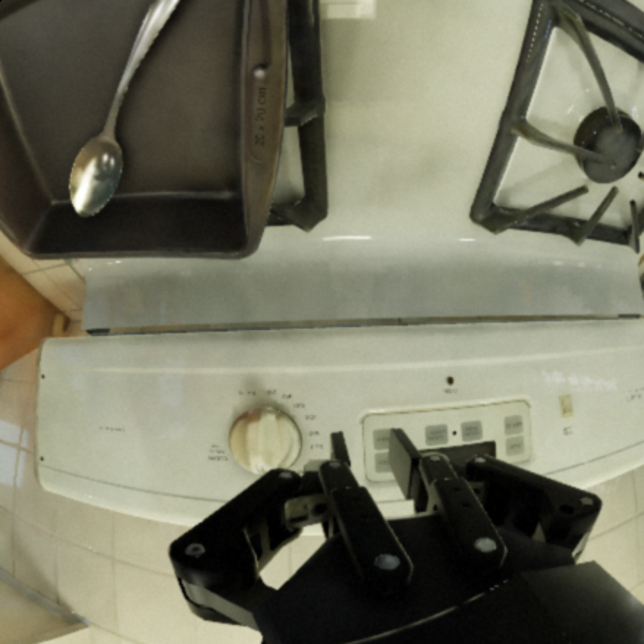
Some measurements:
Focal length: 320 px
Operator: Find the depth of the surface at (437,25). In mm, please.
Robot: 132 mm
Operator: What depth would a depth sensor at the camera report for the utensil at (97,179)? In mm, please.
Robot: 183 mm
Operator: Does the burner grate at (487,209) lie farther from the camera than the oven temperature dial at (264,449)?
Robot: yes
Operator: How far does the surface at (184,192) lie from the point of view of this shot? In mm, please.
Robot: 219 mm
